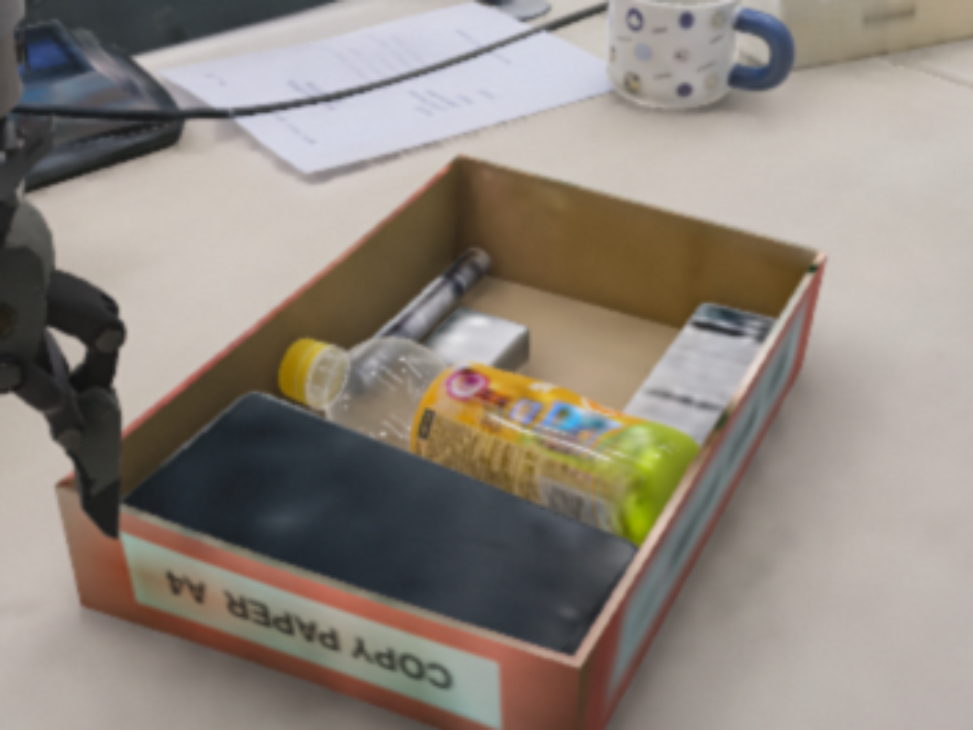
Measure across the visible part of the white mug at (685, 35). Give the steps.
Physical size: about 13.4 cm
Opposite edges: (606, 35), (791, 35)
Size in pixels = 791 - 606 = 185 px
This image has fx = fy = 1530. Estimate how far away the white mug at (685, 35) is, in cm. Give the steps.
Depth = focal length * physical size / size in pixels = 1530 * 13.4 / 185 = 110.8 cm
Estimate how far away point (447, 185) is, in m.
0.877
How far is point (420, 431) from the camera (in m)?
0.690
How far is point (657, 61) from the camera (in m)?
1.107
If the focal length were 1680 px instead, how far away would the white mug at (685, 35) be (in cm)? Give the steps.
Depth = focal length * physical size / size in pixels = 1680 * 13.4 / 185 = 121.7 cm
